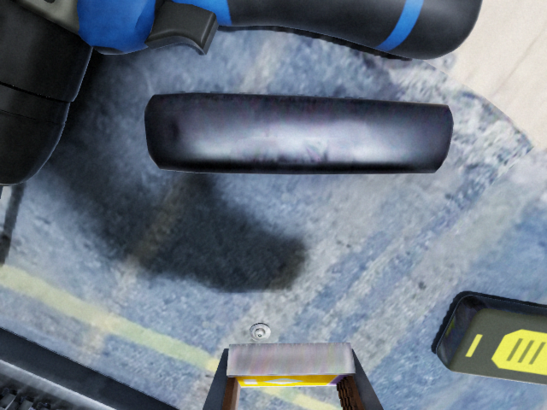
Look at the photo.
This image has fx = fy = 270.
- depth at point 38,308: 19.1 centimetres
- nearer the camera, the black rounded bar located at 220,122 or the screw located at 260,335: the black rounded bar
- point 407,188 camera distance: 18.1 centimetres
